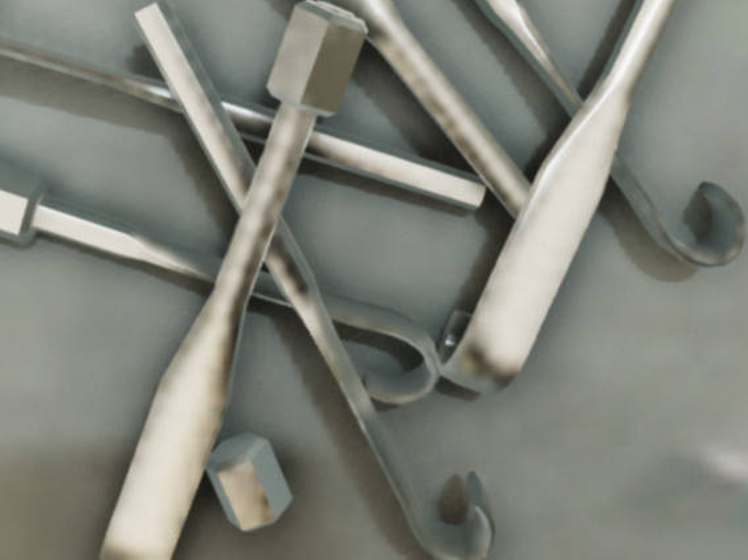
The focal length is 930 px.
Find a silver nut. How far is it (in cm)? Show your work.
Pixel: (252, 460)
Endpoints: (230, 438), (267, 525)
Span in pixels = sqrt((267 - 230)**2 + (525 - 438)**2) = 95 px
True span ~ 1.5 cm
Distance from the camera = focal length * true span / span in pixels = 930 * 1.5 / 95 = 14.7 cm
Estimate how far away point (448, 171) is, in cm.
14.1
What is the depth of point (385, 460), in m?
0.140
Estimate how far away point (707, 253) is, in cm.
14.6
